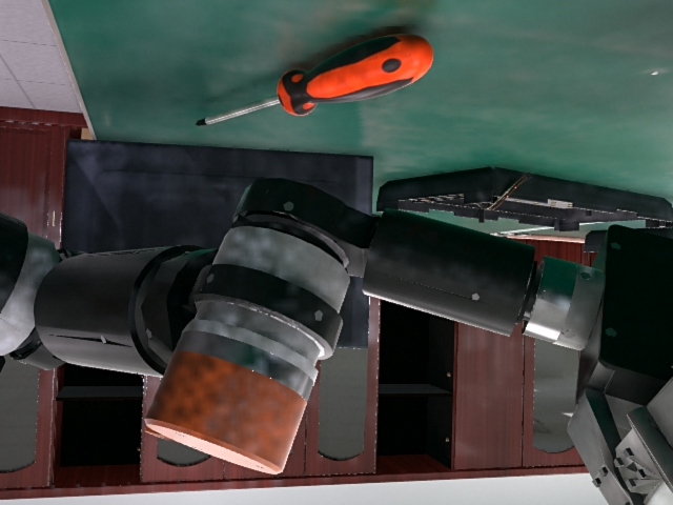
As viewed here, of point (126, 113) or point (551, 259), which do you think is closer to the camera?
point (551, 259)

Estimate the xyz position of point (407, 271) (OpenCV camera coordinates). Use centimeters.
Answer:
(3.4, 0.9, 34.4)

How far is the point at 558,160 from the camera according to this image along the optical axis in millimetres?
667

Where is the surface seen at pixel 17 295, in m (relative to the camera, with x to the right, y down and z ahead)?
(-0.210, 0.028, 0.470)

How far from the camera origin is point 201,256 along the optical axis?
1.239ft

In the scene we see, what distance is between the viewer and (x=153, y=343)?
0.375 meters

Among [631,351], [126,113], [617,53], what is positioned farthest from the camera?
[126,113]

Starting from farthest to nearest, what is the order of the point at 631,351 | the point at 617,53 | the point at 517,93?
the point at 517,93 > the point at 617,53 > the point at 631,351

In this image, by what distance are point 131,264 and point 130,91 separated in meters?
0.129

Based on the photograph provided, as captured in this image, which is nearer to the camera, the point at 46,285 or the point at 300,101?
the point at 300,101

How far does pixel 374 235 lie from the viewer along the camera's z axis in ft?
1.141

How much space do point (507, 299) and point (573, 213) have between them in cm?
74.0

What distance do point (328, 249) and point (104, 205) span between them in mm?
344

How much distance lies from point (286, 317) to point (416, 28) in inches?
5.80

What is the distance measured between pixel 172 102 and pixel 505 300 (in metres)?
0.277

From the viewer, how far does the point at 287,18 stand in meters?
0.326

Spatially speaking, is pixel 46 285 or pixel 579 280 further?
pixel 46 285

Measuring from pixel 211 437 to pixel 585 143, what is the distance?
418mm

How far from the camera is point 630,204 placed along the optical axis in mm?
847

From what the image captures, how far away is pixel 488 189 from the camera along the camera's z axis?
0.702 metres

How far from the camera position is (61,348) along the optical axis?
17.86 inches

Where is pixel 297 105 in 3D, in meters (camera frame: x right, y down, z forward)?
(-0.022, -0.081, 0.394)

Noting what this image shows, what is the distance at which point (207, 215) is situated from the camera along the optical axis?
641mm
